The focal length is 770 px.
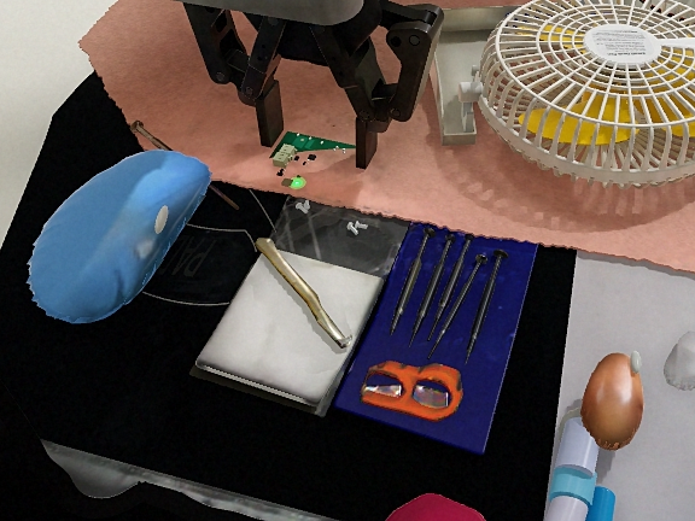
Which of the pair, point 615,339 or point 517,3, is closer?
point 615,339

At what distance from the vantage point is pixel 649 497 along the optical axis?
0.321 m

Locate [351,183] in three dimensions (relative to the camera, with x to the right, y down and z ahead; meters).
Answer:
(0.002, -0.045, 0.454)

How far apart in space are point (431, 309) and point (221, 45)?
7.91 inches

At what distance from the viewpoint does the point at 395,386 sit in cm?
35.3

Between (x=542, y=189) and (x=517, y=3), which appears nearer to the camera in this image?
(x=542, y=189)

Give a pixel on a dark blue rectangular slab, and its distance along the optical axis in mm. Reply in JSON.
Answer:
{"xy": [478, 386], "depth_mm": 354}

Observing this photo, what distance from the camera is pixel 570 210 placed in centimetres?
43.4

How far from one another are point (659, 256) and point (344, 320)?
0.173m

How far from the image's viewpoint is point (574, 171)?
42.7 cm

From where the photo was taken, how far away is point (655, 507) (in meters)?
0.318

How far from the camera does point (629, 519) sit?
0.315m

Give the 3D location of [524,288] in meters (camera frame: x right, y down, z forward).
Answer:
(0.091, 0.015, 0.395)

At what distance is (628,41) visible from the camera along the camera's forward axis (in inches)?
17.65

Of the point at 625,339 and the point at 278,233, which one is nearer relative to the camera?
the point at 625,339

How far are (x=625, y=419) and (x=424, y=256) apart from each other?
0.138 metres

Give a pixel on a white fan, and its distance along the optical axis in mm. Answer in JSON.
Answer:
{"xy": [671, 76], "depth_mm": 466}

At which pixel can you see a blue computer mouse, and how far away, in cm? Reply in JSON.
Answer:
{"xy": [74, 274], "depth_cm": 39.3}

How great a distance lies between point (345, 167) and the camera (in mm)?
465

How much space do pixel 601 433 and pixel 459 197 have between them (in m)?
0.169
